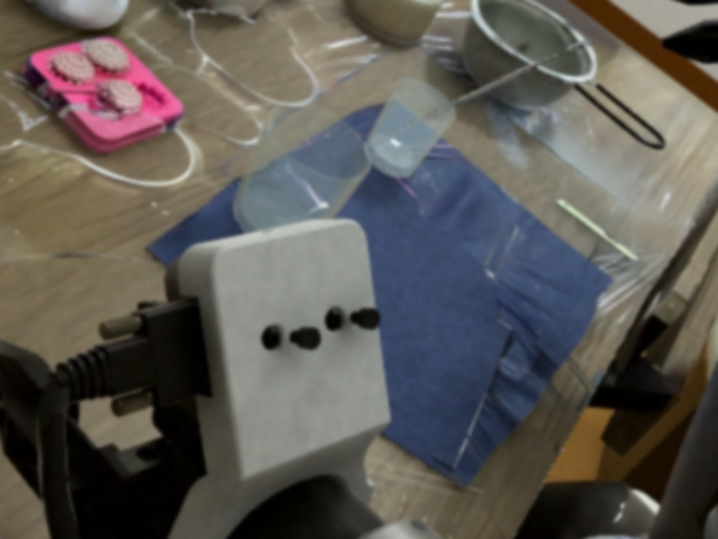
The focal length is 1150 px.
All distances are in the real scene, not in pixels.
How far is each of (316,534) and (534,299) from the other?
1.895 feet

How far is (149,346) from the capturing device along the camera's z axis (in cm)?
26.5

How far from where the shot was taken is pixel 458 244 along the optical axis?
85.0cm

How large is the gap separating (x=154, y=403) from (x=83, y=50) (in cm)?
56.0

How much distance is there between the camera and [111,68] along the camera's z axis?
2.546 ft

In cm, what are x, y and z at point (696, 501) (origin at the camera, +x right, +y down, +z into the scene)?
(15.5, 10.7, 53.0)

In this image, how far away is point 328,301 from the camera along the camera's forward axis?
28.9cm

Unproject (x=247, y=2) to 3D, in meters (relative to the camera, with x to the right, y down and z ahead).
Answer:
(-0.090, -0.216, 0.922)

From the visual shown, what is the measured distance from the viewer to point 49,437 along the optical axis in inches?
9.75

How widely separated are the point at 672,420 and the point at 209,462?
1356 mm

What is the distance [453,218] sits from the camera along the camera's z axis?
87.1 cm

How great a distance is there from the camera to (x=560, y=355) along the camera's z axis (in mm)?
813

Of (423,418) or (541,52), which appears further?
(541,52)

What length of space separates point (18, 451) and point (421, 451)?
1.232 ft

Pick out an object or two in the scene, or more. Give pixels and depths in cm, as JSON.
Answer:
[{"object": "clear cup", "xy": [406, 128], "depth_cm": 83.8}]

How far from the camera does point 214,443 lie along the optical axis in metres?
0.278
